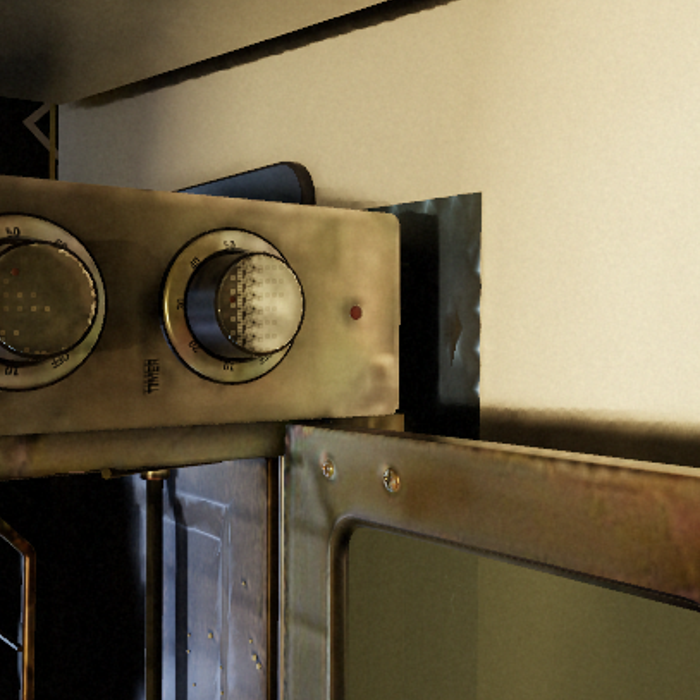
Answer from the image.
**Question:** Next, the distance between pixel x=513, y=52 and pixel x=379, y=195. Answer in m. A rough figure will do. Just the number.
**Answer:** 0.09

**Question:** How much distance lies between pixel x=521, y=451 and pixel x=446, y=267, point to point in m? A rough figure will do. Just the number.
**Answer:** 0.14

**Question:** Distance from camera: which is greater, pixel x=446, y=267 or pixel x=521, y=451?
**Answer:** pixel x=446, y=267

